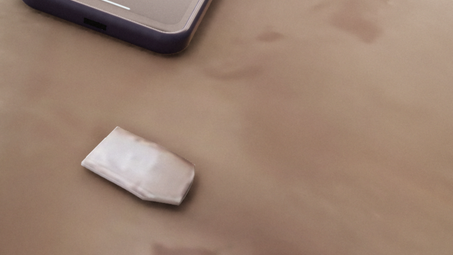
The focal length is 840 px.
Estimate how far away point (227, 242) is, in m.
0.315
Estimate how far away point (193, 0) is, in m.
0.403
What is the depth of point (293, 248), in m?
0.321
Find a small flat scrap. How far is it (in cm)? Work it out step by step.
Position in the image: (143, 176)
Edges: (100, 143), (187, 192)
Span in the image = √((187 − 100)² + (192 − 143)²) = 100 px
Physical span ≈ 4.1 cm
Distance = focal length × physical span / span in the image = 840 × 4.1 / 100 = 34.4 cm
